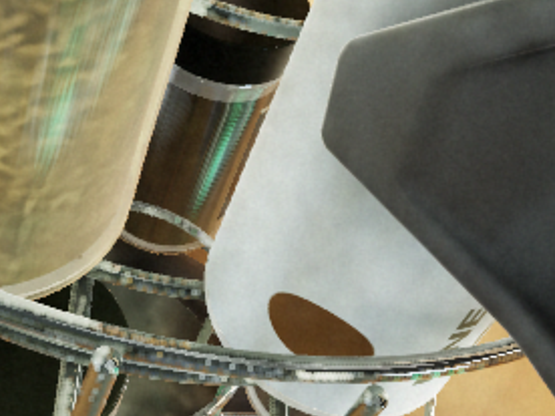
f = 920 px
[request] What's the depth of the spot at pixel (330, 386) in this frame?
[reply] 0.122m
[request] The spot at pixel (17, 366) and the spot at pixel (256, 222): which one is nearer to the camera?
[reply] The spot at pixel (256, 222)
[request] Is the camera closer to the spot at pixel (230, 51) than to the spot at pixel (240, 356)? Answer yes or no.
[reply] No
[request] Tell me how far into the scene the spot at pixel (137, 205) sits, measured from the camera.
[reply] 0.271m
